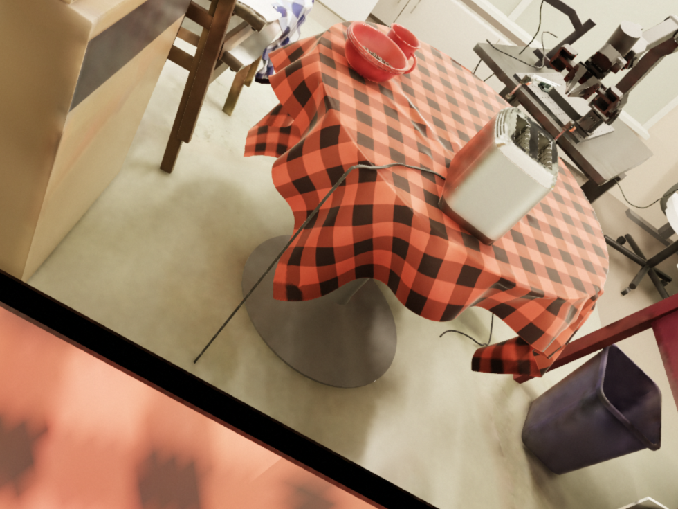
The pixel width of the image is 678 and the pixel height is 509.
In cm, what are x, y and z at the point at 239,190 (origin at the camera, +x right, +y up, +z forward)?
(-35.1, 22.5, 203.5)

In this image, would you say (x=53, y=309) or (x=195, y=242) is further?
(x=195, y=242)

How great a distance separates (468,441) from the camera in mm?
1907

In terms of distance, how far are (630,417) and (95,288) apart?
1.778 meters

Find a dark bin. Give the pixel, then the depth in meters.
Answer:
(562, 421), 1.912 meters

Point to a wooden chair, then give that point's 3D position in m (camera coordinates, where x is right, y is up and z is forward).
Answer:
(171, 152), at (-0.526, 0.322, 1.827)

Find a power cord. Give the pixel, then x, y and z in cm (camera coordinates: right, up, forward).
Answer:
(324, 199), at (-2.7, 10.5, 111.6)

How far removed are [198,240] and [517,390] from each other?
1.326 m

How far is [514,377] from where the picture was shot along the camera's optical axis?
2252 mm

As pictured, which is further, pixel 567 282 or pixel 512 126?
pixel 567 282

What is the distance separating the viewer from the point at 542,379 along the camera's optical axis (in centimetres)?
236.5

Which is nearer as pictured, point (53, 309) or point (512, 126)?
point (512, 126)

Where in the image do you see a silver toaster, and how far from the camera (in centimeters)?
(506, 151), 105.9 centimeters

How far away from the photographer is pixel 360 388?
1.787 metres

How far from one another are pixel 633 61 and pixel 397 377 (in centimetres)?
112.9

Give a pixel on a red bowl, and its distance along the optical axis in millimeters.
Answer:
[358, 58], 1290 millimeters

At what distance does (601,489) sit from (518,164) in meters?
1.622

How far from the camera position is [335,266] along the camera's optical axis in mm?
1205

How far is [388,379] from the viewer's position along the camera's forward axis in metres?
1.878

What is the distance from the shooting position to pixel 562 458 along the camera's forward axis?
1.978 m

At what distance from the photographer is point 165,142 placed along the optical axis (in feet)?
6.477

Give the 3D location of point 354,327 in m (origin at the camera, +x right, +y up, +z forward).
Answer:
(0.050, -0.234, 1.852)
